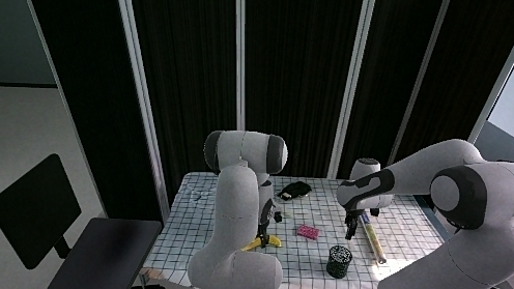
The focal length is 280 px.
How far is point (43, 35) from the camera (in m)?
1.579
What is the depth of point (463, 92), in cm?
140.3
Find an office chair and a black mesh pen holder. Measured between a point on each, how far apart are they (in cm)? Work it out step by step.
Office chair: at (28, 230), depth ≈ 128.4 cm
Black mesh pen holder: at (338, 271), depth ≈ 116.5 cm
Difference in the image plane ≈ 139.9 cm
Depth difference = 128.4 - 116.5 = 11.9 cm
Total distance = sqrt(difference in the image plane^2 + depth difference^2) = sqrt(139.9^2 + 11.9^2) = 140.4 cm
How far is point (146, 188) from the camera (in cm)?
197.8
